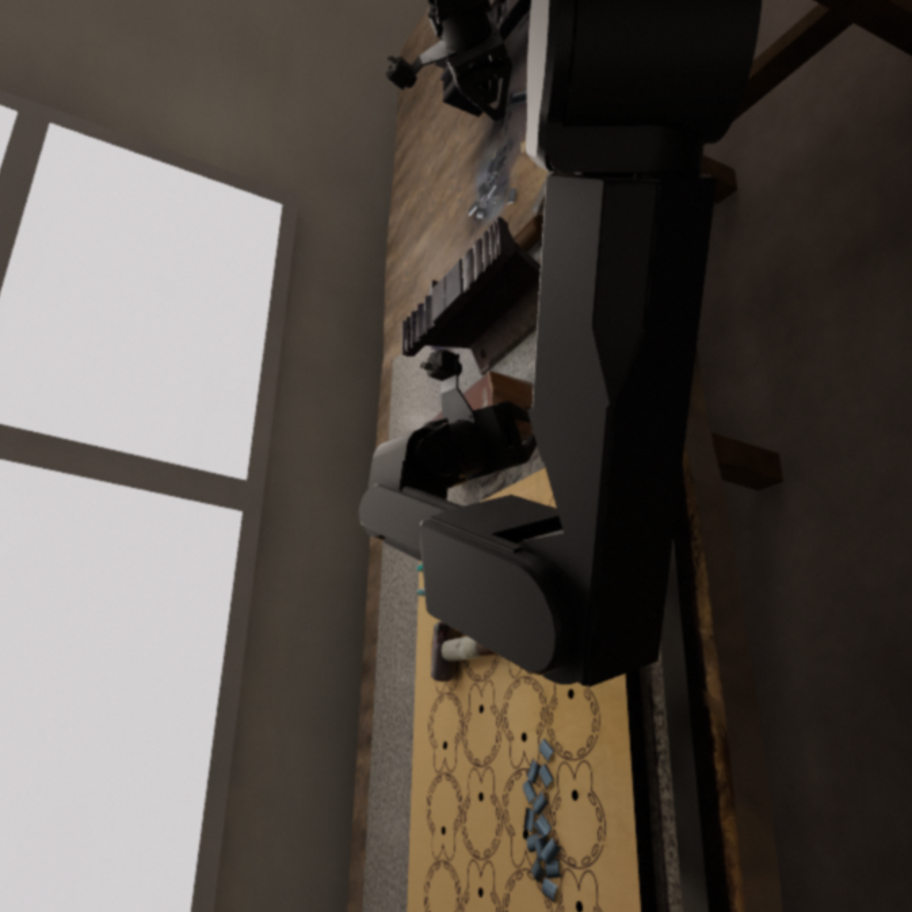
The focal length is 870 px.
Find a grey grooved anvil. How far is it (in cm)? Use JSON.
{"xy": [484, 321], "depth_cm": 120.8}
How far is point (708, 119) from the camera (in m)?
0.47
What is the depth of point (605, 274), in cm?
49.8
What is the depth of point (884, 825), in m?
1.55
